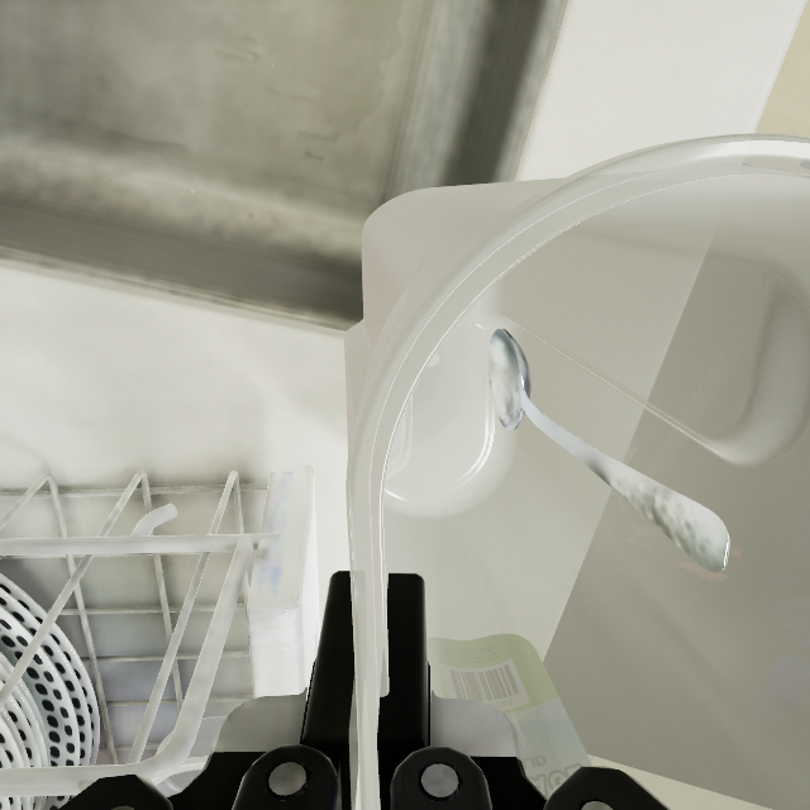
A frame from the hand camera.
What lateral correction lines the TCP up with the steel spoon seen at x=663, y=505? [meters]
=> 0.071 m to the right.
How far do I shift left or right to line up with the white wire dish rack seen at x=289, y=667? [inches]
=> 1.3 in to the left.
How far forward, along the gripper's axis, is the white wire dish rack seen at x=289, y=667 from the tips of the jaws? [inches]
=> 2.5 in.
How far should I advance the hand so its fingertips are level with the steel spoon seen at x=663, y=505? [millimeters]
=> 44 mm.
